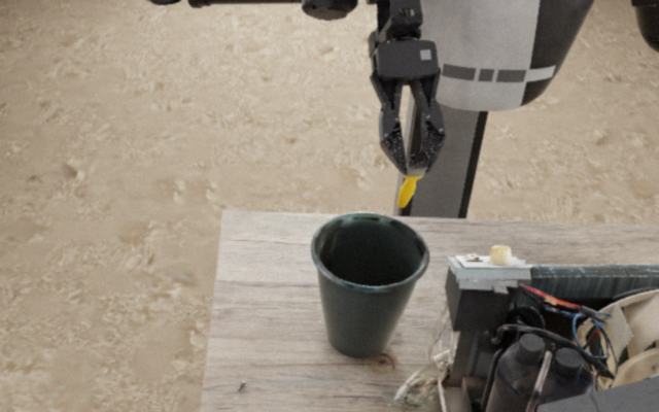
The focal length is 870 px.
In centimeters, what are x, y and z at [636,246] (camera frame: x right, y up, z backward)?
(56.6, -7.5, -161.0)

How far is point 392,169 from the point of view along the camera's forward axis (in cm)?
302.5

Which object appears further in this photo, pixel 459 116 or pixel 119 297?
pixel 119 297

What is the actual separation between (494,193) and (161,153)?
1.147 m

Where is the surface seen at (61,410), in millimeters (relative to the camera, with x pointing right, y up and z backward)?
(-663, -505, -2161)

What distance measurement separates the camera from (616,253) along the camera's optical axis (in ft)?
5.219

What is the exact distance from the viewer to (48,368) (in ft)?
7.415

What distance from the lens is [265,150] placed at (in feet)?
10.041

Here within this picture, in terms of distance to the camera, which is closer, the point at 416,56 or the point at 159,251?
the point at 416,56

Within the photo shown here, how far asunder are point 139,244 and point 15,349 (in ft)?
1.639

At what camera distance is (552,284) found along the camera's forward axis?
1.186 meters

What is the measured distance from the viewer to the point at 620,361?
128.8 cm

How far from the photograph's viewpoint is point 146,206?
278.6 cm

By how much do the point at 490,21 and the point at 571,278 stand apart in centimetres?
40.7

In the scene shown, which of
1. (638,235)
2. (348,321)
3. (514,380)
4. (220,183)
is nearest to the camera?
(514,380)

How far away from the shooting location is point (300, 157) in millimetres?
3046

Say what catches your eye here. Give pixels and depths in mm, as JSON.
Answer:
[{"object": "dark green bucket", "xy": [359, 286], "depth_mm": 1212}, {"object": "white power cord", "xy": [446, 305], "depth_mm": 1249}, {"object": "yellow handled brush", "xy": [417, 170], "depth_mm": 1158}]

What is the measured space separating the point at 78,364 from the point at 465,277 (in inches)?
58.02
